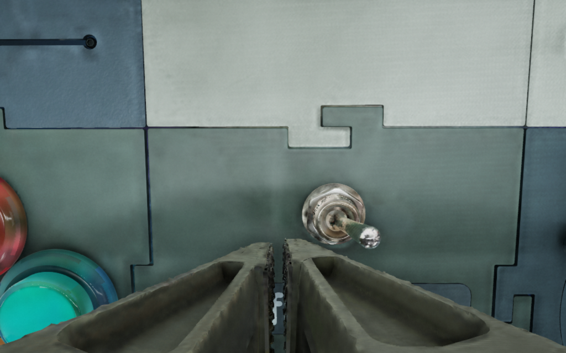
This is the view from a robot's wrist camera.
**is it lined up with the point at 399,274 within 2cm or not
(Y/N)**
N

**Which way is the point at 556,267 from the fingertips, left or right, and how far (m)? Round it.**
Looks like 0.08m right.

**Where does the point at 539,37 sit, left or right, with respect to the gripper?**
Should be right.

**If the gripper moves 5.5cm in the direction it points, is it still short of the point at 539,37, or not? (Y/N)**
N

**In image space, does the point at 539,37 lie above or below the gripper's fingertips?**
The point at 539,37 appears above the gripper's fingertips in the camera image.

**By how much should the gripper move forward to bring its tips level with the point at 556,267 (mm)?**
17mm more.

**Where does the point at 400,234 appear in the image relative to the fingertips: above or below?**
In the image, the point at 400,234 is above the fingertips.

